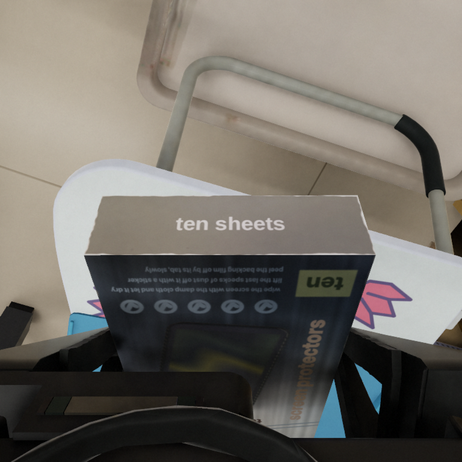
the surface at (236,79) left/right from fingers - 0.006 metres to the right
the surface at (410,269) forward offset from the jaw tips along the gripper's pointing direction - 0.161 metres
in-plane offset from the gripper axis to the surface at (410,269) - 0.140 metres to the right, 0.035 metres down
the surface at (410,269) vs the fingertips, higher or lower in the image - higher
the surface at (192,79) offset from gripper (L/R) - 0.038 metres to the left
